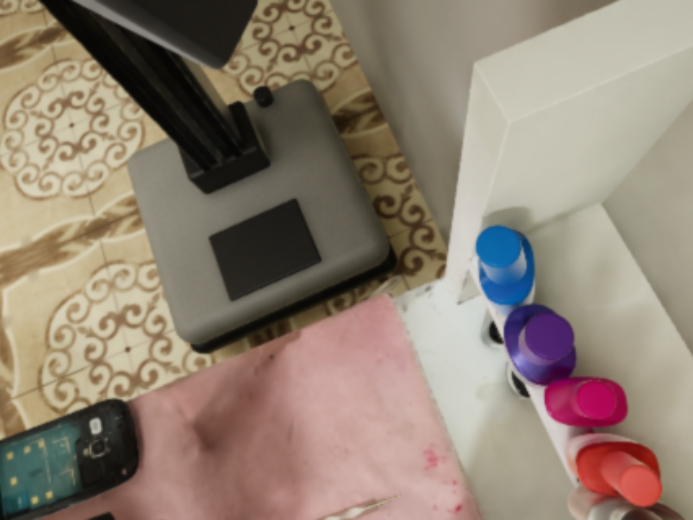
What's the camera's distance to the point at column 128, row 191? (in mm)
Answer: 1390
Which is the more distant of the point at column 238, row 235 and the point at column 662, row 123?
Answer: point at column 238, row 235
From where this photo was taken, how far away is the point at column 118, row 383? (in mm)
Answer: 1252
Which is at a greater distance from the camera, the point at column 670, row 494 or the point at column 150, row 300?
Answer: point at column 150, row 300
How far is the point at column 499, row 165 from me, looking through this camera? (in mm)
Answer: 158
Distance from the point at column 118, row 383 to the point at column 238, row 235? (in mm)
Answer: 500
